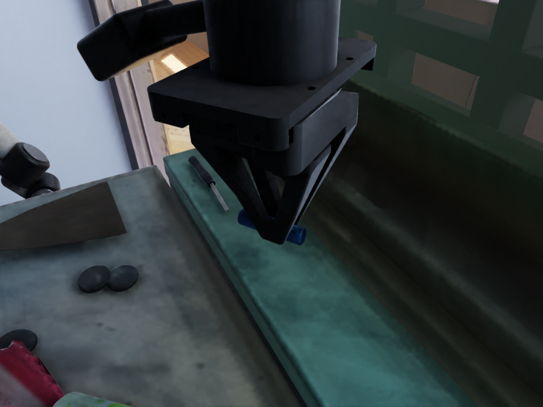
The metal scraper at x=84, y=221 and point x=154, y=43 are 15.7 cm apart.
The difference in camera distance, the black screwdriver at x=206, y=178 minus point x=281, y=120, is 17.7 cm.
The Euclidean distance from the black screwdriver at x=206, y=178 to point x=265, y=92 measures 16.8 cm.
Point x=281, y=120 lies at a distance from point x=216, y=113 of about 2.6 cm.
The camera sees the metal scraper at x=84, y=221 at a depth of 31.6 cm.
